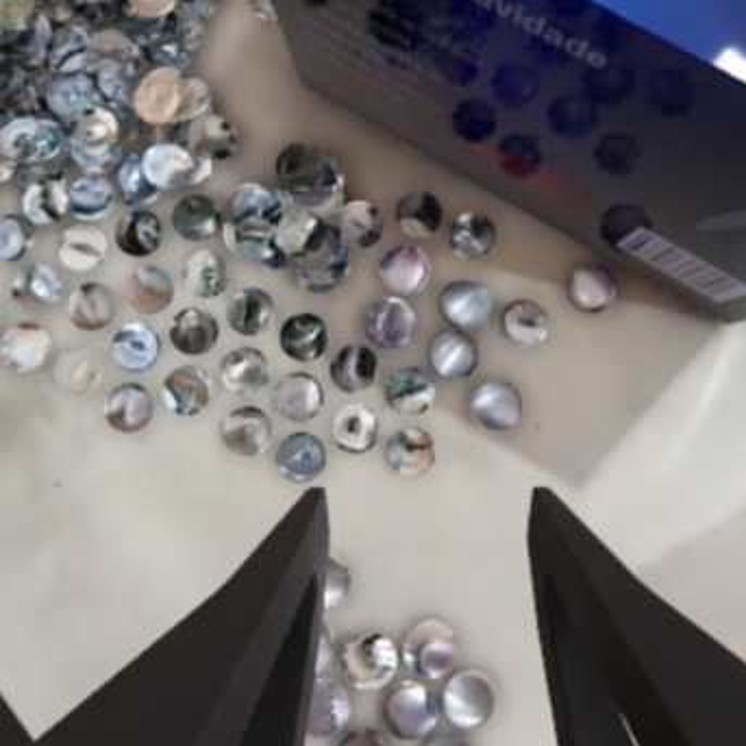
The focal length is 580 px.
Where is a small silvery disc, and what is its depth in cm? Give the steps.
Position in the image: (492, 414)
Opposite edges: (477, 387), (515, 424)
Size in the image = √((515 - 477)² + (424 - 387)²) = 53 px
Physical size ≈ 2.2 cm
Distance from the camera = focal length × physical size / size in the image = 580 × 2.2 / 53 = 24.1 cm
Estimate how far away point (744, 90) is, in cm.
12.5
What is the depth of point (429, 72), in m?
0.187
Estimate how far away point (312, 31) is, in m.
0.205
